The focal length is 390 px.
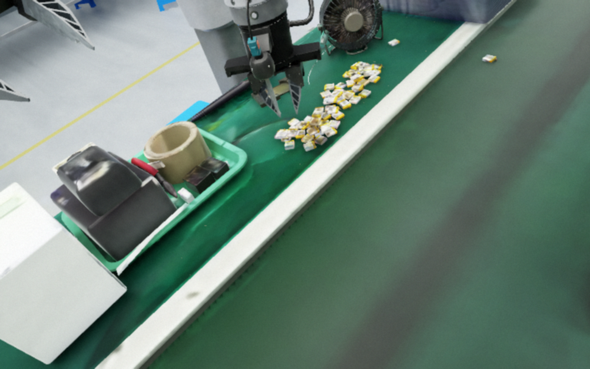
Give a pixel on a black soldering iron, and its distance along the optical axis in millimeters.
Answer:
(222, 98), 801 millimeters

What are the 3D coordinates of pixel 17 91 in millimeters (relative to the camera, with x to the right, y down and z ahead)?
(-236, -79, 330)

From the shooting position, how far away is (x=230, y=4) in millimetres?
485

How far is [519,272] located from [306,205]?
277mm

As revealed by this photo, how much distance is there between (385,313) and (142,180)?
0.372m

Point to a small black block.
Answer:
(217, 166)

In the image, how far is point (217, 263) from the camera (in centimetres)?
52.5

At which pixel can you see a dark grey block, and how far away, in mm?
[101,192], 504 mm

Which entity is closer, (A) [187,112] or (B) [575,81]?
(B) [575,81]

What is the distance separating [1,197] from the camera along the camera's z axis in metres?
0.497

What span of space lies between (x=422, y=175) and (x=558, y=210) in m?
0.168

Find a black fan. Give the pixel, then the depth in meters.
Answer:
[351, 21], 0.776 meters

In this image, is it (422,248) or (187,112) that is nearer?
(422,248)

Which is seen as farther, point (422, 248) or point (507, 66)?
point (507, 66)

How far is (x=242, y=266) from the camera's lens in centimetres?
51.3

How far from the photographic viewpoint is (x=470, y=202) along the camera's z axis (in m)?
0.509

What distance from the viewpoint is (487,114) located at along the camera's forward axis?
0.616 metres

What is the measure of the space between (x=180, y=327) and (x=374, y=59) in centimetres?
61.5

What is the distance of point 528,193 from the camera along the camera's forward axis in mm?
497

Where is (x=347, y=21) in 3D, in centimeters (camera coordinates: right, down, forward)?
(10.5, -32.5, 77.6)

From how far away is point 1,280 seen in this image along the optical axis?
39.7 centimetres
